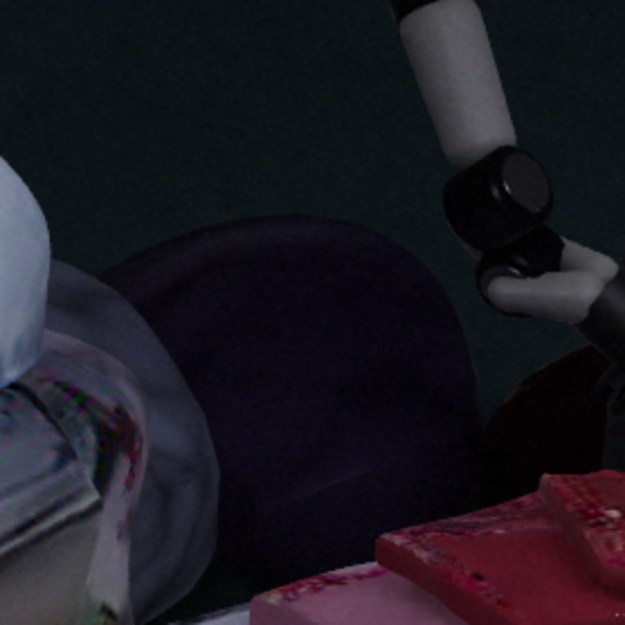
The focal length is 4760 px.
<question>How far into the scene is the surface at (569, 493), counting from the camera, in meters?</question>
<answer>3.62</answer>
<question>Estimate the true distance between the surface at (484, 257) and the surface at (612, 313). (in meters)</question>
<answer>0.10</answer>
<question>Depth of the surface at (612, 313) from the viewer, in meters?</question>
<answer>3.46</answer>
<question>What's the z-distance of the surface at (484, 257) from the camera, in meters?</question>
<answer>3.49</answer>
